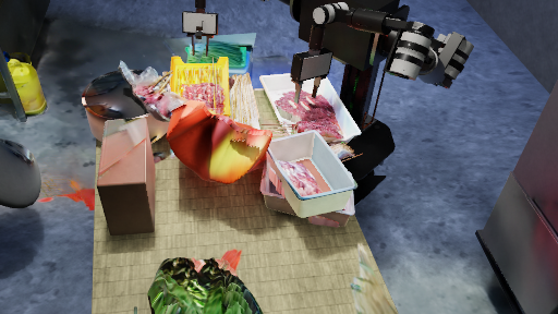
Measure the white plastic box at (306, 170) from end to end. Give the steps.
Actual size ≈ 26.6 cm
Edges: (284, 136), (334, 210)
Apparent size = √((334 − 284)² + (210 − 136)²) = 89 px
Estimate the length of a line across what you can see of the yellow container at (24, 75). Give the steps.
Actual size ≈ 36.4 cm
Edges: (16, 52), (39, 115)
Apparent size = √((39 − 16)² + (115 − 52)²) = 67 px
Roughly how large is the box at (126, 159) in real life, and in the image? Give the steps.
Actual size ≈ 33.0 cm
Edges: (126, 119), (126, 234)
Apparent size = 234 − 119 = 115 px
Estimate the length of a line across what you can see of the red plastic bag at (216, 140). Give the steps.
Actual size ≈ 19.9 cm
Edges: (200, 177), (227, 116)
Apparent size = √((227 − 200)² + (177 − 116)²) = 67 px
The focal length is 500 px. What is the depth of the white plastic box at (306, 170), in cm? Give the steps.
Distance = focal length × actual size ÷ apparent size = 500 × 26.6 ÷ 89 = 149.4 cm
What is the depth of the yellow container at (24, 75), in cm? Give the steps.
Distance = focal length × actual size ÷ apparent size = 500 × 36.4 ÷ 67 = 271.6 cm
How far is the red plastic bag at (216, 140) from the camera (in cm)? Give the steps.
Distance = focal length × actual size ÷ apparent size = 500 × 19.9 ÷ 67 = 148.5 cm
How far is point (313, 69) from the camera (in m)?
1.663
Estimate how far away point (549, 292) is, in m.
1.834
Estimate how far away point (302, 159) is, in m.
1.565
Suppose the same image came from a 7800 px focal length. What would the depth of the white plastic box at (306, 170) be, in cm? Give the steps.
Distance = focal length × actual size ÷ apparent size = 7800 × 26.6 ÷ 89 = 2331.2 cm
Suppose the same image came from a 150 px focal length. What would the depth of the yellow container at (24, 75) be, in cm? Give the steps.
Distance = focal length × actual size ÷ apparent size = 150 × 36.4 ÷ 67 = 81.5 cm
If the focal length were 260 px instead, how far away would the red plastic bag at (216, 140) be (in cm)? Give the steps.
Distance = focal length × actual size ÷ apparent size = 260 × 19.9 ÷ 67 = 77.2 cm
